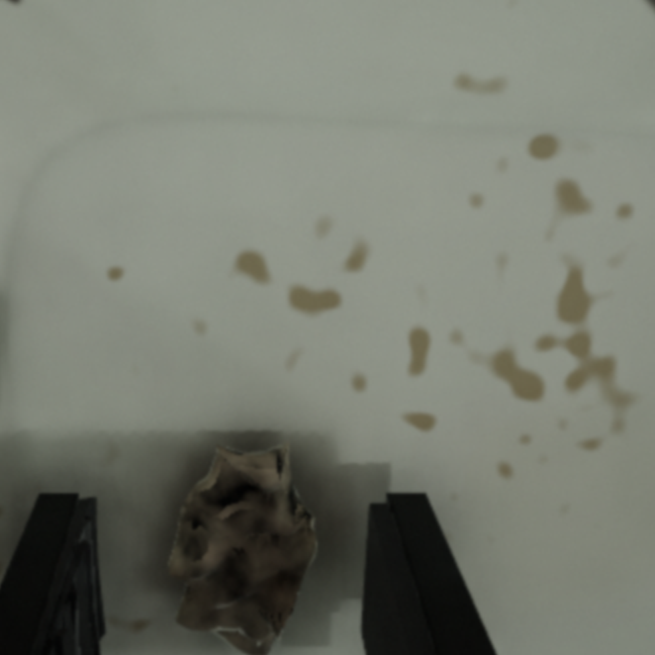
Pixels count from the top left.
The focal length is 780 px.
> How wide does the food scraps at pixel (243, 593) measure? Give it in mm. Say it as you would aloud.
twenty-four millimetres
